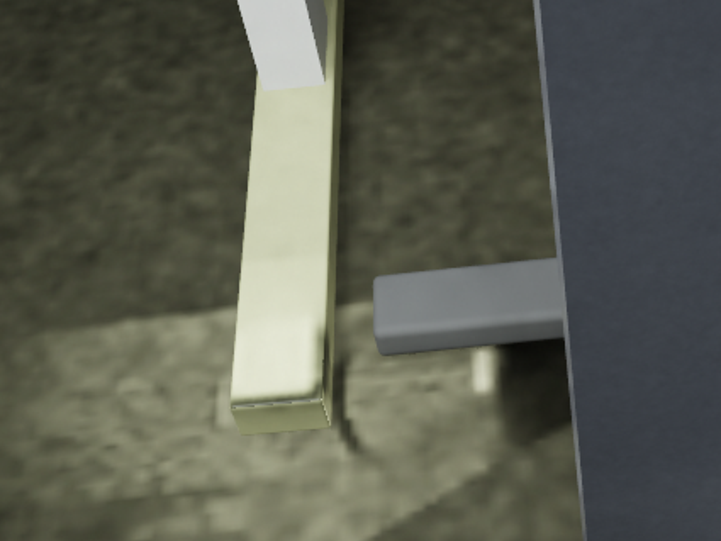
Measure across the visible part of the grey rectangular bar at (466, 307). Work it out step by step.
Real size ≈ 5.9 cm
Edges: (462, 266), (470, 347)
Size in the image = sqrt((470 - 462)^2 + (347 - 266)^2) = 81 px
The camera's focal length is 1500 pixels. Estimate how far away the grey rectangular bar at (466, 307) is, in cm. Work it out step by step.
Distance = focal length * real size / size in the image = 1500 * 5.9 / 81 = 109.3 cm
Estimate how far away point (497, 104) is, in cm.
121.4
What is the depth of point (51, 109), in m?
1.267
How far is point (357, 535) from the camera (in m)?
0.975
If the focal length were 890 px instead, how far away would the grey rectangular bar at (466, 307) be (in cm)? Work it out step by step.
Distance = focal length * real size / size in the image = 890 * 5.9 / 81 = 64.8 cm
